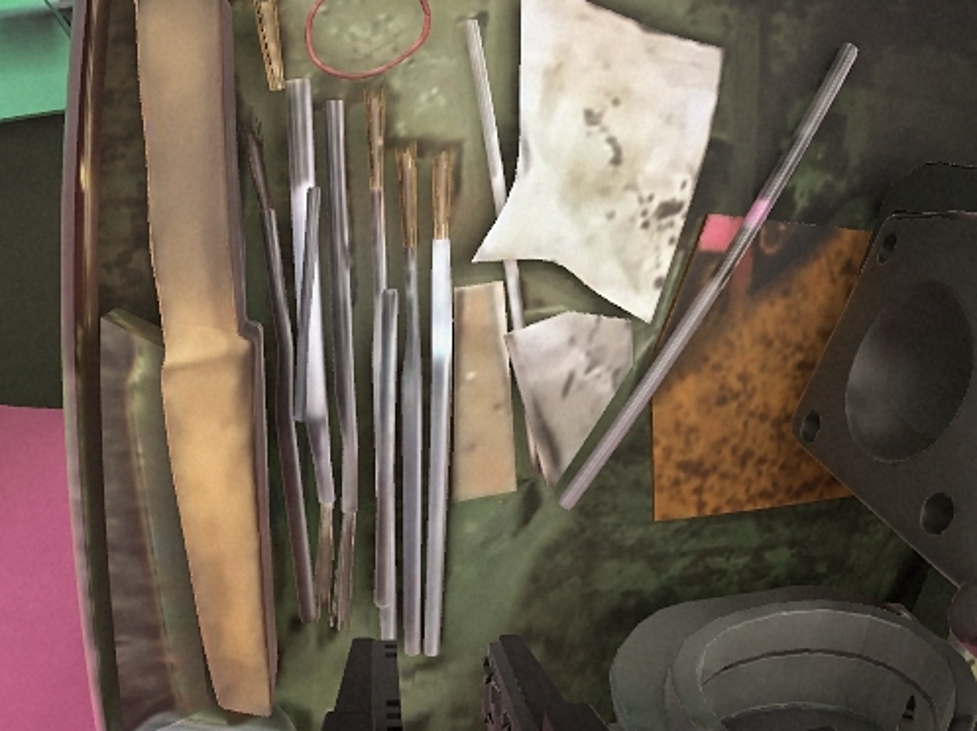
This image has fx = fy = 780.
### The tan card — how far ahead of the fingertips along the approach axis (centimetres)?
8.7

### With respect to the gripper, is the grey paper seen at 584,364 located on the left or on the right?
right

### Across and up/down, how far is the thin grey rod seen at 480,79 from where the TCP is pointing (centimetres)?
1.7 right; 12.6 up

